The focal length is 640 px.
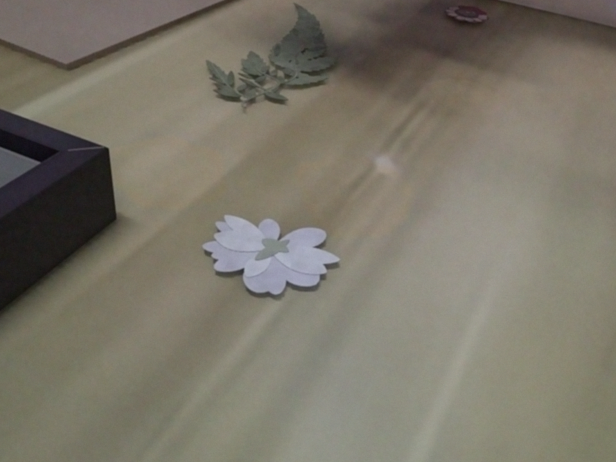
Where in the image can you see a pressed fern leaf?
(312,37)

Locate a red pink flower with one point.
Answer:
(467, 12)

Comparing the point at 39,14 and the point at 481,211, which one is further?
the point at 39,14

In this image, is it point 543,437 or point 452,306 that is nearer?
point 543,437

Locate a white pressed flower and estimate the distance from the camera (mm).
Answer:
(239,243), 176 mm

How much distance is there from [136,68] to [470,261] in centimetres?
15.7

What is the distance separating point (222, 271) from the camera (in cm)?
16.7

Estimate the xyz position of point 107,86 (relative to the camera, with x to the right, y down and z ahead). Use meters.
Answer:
(-0.076, -0.055, 0.246)

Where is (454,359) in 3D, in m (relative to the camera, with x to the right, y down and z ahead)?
(0.035, 0.031, 0.153)

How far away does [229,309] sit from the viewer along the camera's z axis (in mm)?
159

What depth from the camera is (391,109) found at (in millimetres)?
253

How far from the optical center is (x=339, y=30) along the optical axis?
1.033 feet

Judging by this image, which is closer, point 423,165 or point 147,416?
point 147,416

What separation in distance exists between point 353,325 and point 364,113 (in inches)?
4.44

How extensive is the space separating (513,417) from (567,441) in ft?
0.04

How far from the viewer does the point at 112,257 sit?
17.1 cm

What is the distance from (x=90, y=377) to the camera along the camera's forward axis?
0.14 meters

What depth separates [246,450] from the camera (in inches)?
5.09

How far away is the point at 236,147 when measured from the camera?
0.22 m
